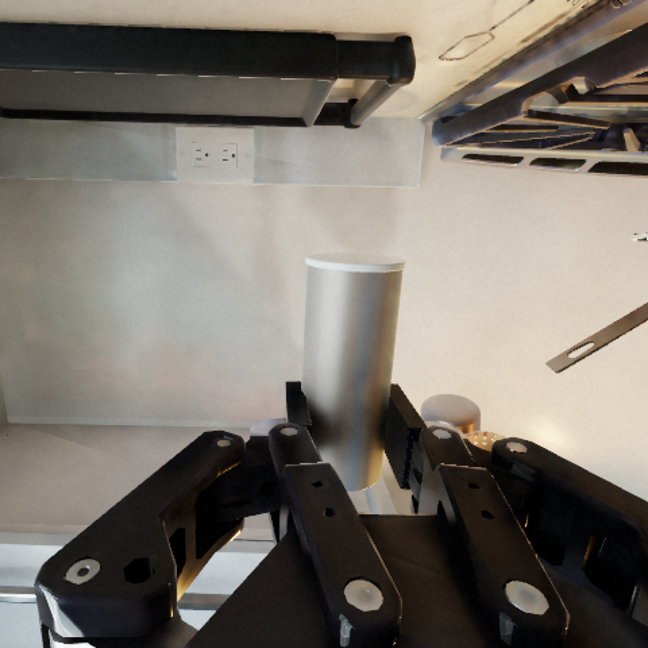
[request] Which way must you shift to be aligned with the metal ladle @ (624, 327): left or right?
[reply] right
[request] What lateral offset separates the black tray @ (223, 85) from the gripper's fingertips in cm? Digits only. Use signs: + is right.
[reply] -7.1
[request] in my own camera frame should I move up or down so I'm pointing straight at the black tray
[reply] up
